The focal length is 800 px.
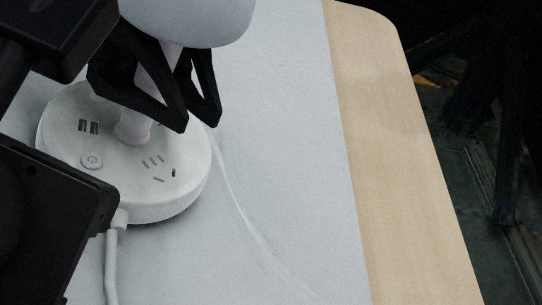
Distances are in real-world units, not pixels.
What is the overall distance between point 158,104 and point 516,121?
1.313 m

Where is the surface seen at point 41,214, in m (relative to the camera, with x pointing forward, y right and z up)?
(0.313, -0.090, -0.024)

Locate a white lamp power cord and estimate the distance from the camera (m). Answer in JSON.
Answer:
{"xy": [110, 245], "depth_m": 0.496}

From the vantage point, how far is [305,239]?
568 mm

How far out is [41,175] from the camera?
31.5 centimetres

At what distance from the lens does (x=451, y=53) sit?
1.729 meters

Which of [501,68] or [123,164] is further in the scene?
[501,68]

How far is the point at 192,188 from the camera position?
0.533 metres

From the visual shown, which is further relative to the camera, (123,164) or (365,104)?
(365,104)

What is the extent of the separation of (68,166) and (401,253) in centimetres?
34.2

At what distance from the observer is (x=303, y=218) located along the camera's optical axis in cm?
58.5

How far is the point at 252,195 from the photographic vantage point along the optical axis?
0.589 metres

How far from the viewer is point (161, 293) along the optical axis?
0.496 metres

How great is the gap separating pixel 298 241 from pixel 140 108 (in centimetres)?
15.4

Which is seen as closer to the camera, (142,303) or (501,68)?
(142,303)

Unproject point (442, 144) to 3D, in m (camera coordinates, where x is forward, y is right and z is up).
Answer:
(1.866, 0.399, 0.019)

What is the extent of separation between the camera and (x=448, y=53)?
5.670 feet

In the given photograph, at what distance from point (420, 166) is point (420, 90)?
1.360m
